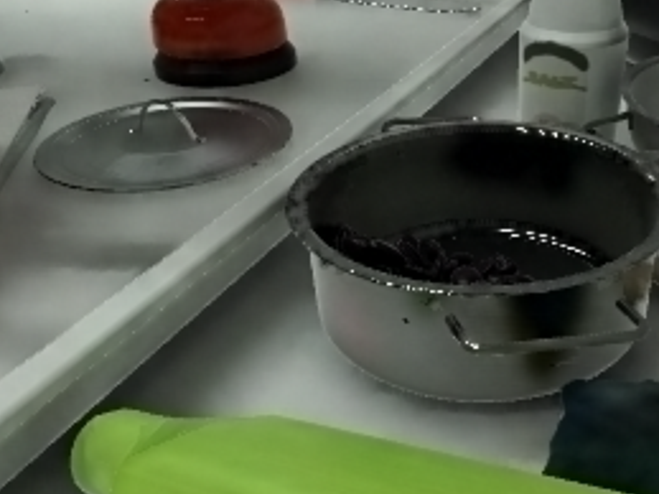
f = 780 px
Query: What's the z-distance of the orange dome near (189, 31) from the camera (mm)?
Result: 393 millimetres.
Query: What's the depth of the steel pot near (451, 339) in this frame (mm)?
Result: 172 millimetres.
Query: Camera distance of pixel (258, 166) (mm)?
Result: 312 millimetres.
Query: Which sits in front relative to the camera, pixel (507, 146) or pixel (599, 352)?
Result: Pixel (599, 352).
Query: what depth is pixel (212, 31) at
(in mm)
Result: 391 millimetres.
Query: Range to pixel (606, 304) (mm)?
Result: 171 millimetres.
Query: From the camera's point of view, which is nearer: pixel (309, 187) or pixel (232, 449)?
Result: Pixel (232, 449).
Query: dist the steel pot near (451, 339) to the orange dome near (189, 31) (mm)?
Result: 266 millimetres.
